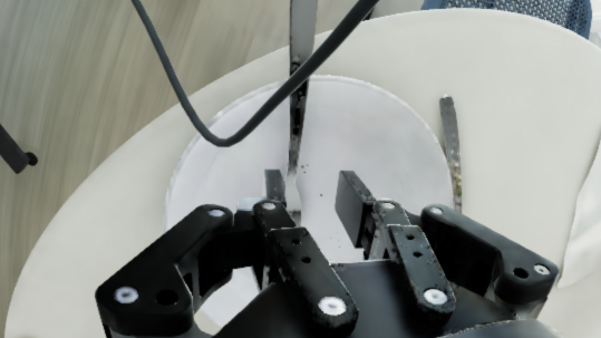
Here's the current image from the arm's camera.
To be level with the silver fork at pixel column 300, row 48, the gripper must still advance 20 millimetres.
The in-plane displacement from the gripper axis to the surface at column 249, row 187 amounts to 28 millimetres left and 27 millimetres down.
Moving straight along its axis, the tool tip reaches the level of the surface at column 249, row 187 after 61 millimetres.
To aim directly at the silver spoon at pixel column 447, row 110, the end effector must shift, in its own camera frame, up.
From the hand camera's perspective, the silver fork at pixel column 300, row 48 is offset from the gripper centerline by 66 millimetres up.
